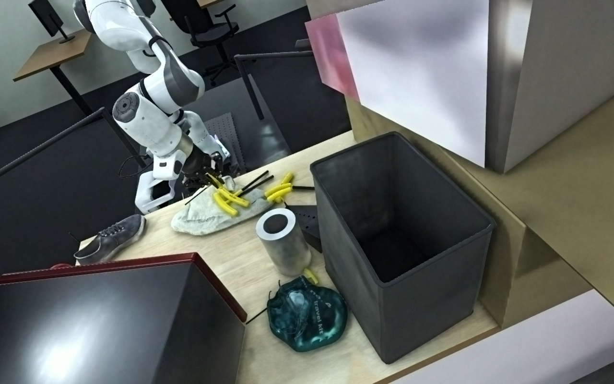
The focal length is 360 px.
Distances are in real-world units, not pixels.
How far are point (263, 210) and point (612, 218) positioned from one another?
841 millimetres

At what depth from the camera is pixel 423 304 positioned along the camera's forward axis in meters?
0.60

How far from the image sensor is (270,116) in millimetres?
1793

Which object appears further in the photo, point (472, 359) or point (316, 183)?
point (472, 359)

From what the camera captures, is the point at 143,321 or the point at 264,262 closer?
the point at 143,321

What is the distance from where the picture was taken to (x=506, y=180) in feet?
1.82

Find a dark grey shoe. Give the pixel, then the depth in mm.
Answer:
(110,246), 1133 mm

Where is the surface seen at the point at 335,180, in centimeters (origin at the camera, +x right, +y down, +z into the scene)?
(6.1, -2.6, 78.4)

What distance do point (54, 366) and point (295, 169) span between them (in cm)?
83.6

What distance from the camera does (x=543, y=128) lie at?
1.792 ft

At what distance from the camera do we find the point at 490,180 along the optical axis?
1.844 feet

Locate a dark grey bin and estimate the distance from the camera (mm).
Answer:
[400,209], 875 mm

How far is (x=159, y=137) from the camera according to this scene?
0.80 meters

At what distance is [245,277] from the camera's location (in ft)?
3.17

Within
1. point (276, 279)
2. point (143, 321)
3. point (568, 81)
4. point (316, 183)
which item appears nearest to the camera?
point (568, 81)

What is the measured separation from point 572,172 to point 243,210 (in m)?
0.84

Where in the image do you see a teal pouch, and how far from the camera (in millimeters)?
[297, 325], 799 millimeters

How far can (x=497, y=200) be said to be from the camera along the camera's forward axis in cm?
53.6

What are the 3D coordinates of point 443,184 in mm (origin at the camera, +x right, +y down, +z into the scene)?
(240, -13, 636)

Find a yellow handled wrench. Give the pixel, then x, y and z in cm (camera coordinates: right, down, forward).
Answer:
(228, 195), at (-25.0, 1.1, 114.9)

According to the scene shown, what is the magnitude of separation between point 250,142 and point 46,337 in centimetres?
116.4
